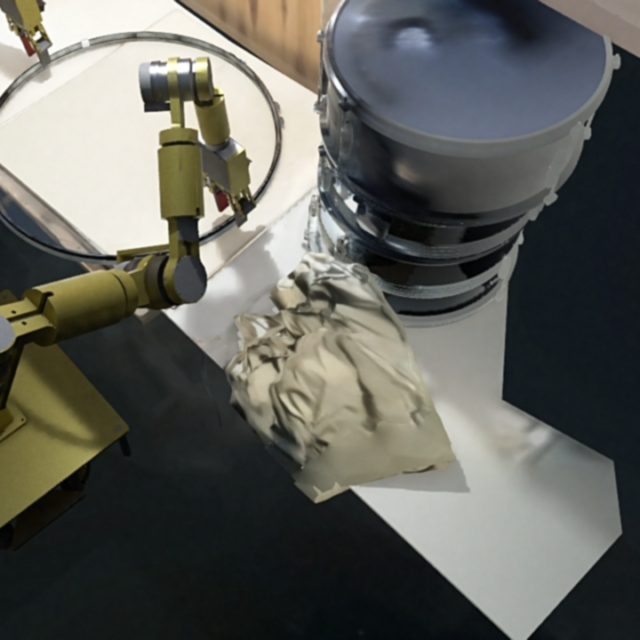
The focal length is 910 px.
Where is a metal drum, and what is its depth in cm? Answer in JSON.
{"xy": [404, 143], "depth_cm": 117.9}
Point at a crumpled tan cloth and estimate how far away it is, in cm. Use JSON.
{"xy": [367, 423], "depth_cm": 141.6}
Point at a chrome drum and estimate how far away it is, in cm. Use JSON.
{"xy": [422, 293], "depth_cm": 147.6}
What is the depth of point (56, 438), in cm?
199.1
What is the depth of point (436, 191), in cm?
124.4
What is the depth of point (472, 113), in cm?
117.9
